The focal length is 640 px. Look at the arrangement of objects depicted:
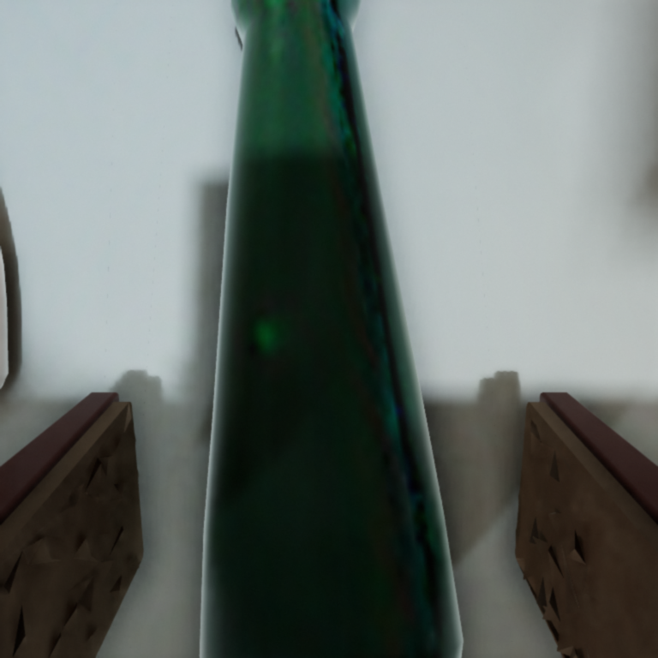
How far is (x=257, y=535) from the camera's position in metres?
0.070

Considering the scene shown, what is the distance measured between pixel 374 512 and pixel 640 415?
0.052 metres

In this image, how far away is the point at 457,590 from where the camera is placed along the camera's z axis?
9.4 centimetres

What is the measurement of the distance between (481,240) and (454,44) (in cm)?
3.5

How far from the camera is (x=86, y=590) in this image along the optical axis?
0.065m

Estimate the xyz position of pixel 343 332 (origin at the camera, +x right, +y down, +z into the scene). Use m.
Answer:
(0.002, 0.000, 0.076)

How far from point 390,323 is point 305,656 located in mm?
38

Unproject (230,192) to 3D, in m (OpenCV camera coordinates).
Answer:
(-0.014, -0.019, 0.089)

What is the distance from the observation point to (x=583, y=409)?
0.076 metres

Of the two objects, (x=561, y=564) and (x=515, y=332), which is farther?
(x=515, y=332)

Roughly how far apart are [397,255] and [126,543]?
0.190 feet

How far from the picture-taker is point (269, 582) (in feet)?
0.225

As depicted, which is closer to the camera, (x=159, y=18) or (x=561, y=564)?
(x=561, y=564)

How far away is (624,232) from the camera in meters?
0.104

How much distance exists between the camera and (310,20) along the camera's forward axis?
0.090m

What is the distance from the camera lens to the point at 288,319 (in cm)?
7.6

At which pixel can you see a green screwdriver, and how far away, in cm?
(323, 384), 7.3 cm

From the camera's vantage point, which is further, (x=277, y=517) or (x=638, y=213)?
(x=638, y=213)
